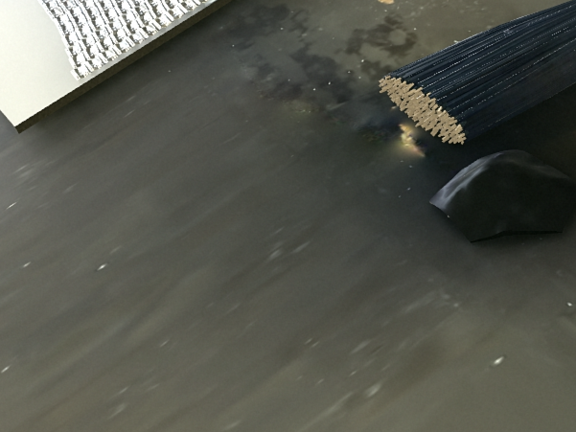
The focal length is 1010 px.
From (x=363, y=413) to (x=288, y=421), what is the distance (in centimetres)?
4.9

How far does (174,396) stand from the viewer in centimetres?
67.3

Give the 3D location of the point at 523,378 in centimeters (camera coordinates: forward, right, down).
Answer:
(61.9, 14.4, 10.0)

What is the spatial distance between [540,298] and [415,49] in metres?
0.29

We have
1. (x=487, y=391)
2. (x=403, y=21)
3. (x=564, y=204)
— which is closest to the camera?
(x=487, y=391)

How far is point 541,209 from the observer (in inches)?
27.31

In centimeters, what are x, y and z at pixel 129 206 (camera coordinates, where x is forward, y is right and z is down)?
(81.5, -12.9, -0.8)

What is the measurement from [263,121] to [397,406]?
309 mm

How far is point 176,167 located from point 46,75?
183 millimetres

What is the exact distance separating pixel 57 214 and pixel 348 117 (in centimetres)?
25.3

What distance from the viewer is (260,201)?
2.563ft

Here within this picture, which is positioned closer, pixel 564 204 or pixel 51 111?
pixel 564 204

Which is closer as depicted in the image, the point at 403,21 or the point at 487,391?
the point at 487,391

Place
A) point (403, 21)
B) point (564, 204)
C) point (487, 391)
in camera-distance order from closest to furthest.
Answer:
point (487, 391) < point (564, 204) < point (403, 21)

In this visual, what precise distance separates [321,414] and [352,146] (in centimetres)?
24.5

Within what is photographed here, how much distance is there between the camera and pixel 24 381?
0.71m

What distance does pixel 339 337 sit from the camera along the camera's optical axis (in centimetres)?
67.3

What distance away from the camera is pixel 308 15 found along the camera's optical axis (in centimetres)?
93.3

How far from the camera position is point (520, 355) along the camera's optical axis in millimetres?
630

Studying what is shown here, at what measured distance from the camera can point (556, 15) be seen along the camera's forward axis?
77.5 cm

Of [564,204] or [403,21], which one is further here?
[403,21]

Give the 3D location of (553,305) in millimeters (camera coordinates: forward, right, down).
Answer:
(650, 170, 57)

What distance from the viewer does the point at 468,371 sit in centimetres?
63.2
